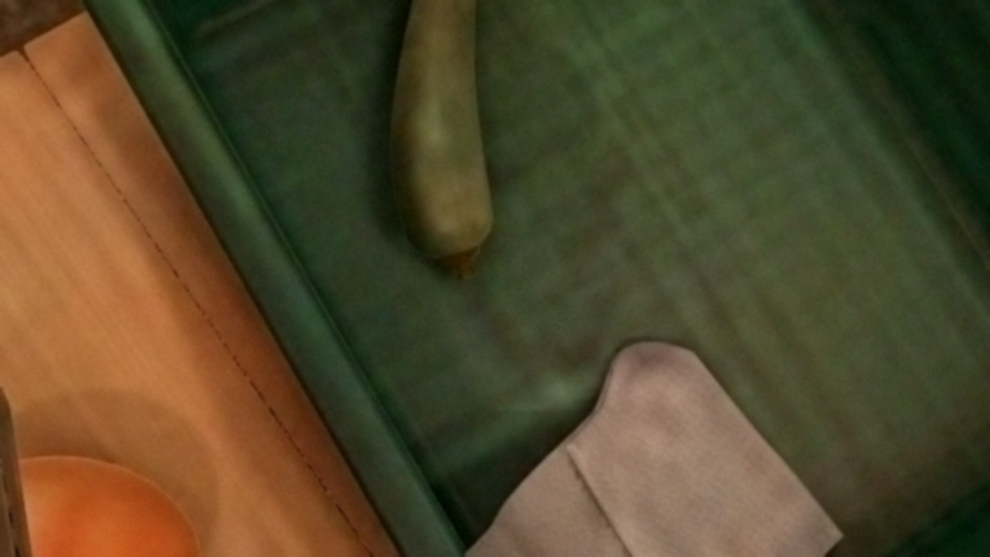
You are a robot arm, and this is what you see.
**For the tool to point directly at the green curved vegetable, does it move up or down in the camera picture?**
up

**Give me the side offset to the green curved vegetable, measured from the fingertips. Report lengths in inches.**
left: 1.0

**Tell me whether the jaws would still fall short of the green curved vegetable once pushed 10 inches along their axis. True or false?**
False

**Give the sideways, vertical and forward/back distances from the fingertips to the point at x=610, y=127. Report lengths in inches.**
right: 1.4, up: 0.6 and forward: 10.0

